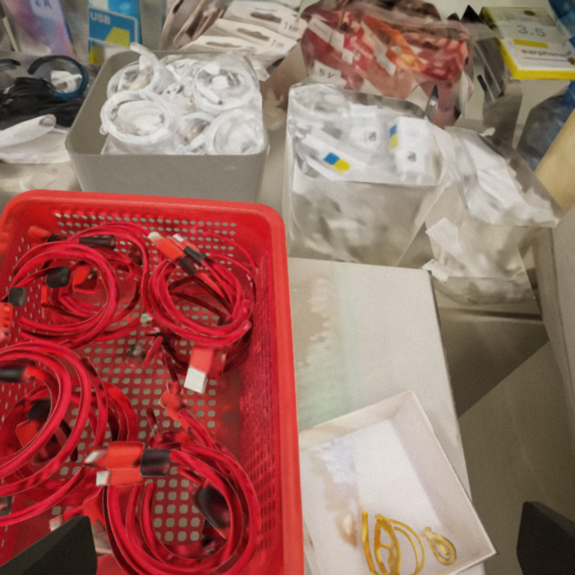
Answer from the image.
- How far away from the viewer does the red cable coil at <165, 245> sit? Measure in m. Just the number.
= 0.273
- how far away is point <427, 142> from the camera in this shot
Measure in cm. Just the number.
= 45.2
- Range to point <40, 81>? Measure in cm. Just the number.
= 44.5
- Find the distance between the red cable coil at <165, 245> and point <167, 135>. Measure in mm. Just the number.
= 155
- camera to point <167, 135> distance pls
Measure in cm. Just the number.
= 39.2
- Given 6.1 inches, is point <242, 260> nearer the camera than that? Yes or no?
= No.
